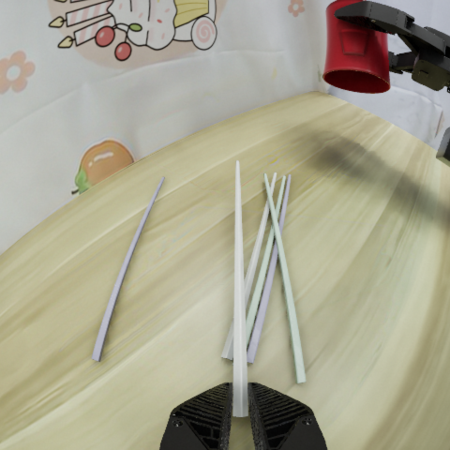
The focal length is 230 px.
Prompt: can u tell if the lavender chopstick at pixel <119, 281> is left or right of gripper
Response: left

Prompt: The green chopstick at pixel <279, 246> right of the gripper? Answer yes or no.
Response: yes

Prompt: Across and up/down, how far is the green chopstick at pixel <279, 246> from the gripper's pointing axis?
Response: right: 41 mm; up: 92 mm

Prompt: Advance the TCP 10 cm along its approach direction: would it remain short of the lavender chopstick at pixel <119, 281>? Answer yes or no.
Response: no

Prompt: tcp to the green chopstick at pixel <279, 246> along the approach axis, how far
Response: roughly 95 mm

